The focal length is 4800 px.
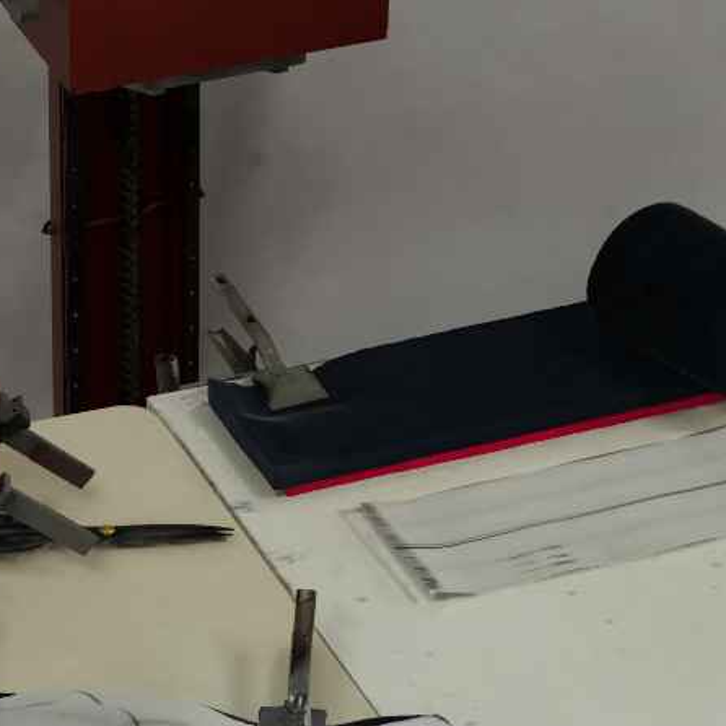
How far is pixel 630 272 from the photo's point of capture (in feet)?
13.628

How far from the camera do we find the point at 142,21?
13.753 ft

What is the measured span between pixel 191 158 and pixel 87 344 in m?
0.230

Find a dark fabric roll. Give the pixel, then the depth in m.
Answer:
[661,310], 4.131 m

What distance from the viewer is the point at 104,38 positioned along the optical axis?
4.185 meters

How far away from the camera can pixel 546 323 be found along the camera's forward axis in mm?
4276

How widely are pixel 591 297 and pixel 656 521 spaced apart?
248 mm

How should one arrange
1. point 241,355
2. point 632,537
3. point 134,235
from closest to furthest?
point 632,537
point 241,355
point 134,235

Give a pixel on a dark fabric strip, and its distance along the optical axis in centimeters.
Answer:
(528, 375), 419.8 centimeters

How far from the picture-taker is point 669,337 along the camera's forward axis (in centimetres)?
413.0

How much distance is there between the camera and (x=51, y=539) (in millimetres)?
3980

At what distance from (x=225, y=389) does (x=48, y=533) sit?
306mm

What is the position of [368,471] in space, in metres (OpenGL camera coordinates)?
(0.005, -0.092, -4.091)

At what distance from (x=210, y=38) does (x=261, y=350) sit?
0.916 ft

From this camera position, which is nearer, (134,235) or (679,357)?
(679,357)

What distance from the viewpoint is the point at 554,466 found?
13.511 feet

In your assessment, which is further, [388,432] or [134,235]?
[134,235]

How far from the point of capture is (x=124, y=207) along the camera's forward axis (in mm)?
4595

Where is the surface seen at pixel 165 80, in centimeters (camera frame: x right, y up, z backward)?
(-17.5, 25.0, -424.1)
